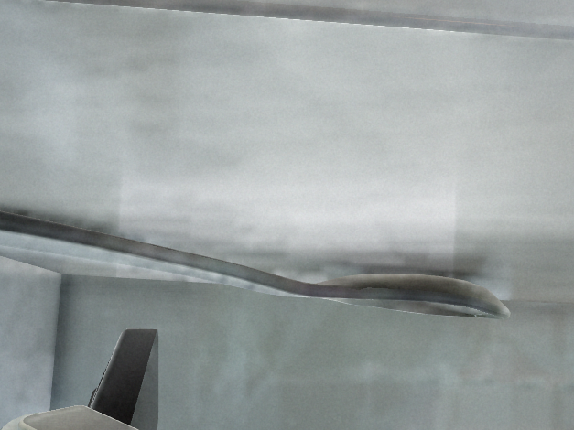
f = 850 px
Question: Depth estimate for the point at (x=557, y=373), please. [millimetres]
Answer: The camera's distance to the point at (x=557, y=373) comes out to 322 millimetres.

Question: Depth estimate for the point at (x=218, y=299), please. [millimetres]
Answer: The camera's distance to the point at (x=218, y=299) comes out to 313 millimetres.

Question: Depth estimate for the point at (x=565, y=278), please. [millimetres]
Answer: The camera's distance to the point at (x=565, y=278) comes out to 181 millimetres.

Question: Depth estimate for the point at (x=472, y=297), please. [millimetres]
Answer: The camera's distance to the point at (x=472, y=297) comes out to 181 millimetres.

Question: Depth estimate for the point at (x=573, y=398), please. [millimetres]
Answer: The camera's distance to the point at (x=573, y=398) comes out to 321 millimetres.

